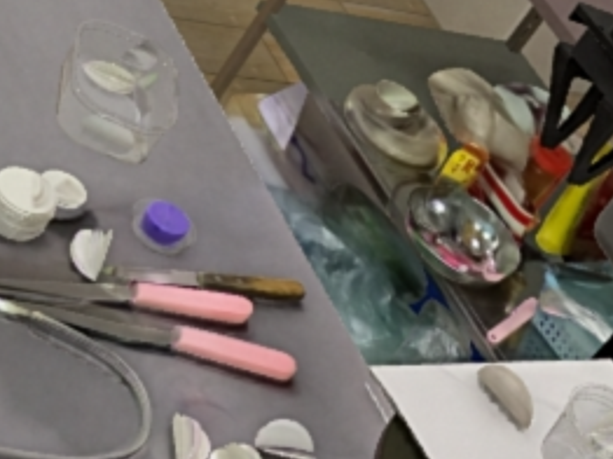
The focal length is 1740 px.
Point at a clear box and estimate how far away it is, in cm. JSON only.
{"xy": [122, 129], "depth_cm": 151.7}
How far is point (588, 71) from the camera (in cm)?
118.9
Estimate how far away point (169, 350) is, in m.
1.41
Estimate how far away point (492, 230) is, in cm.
258.9
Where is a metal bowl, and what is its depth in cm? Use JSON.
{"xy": [508, 249], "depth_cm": 257.4}
